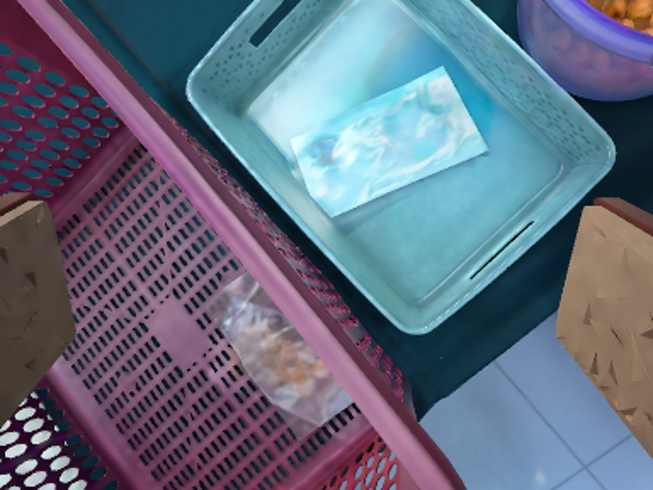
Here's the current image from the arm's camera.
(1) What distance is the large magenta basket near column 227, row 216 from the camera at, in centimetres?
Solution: The camera is 23.2cm from the large magenta basket near column 227, row 216.
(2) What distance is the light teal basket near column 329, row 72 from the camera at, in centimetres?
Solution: The camera is 50.3cm from the light teal basket near column 329, row 72.
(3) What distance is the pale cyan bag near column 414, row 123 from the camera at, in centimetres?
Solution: The camera is 47.8cm from the pale cyan bag near column 414, row 123.
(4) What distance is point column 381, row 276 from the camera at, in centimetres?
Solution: The camera is 47.8cm from point column 381, row 276.
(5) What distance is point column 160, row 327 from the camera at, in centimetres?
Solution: The camera is 55.9cm from point column 160, row 327.
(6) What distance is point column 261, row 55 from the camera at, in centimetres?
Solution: The camera is 49.0cm from point column 261, row 55.
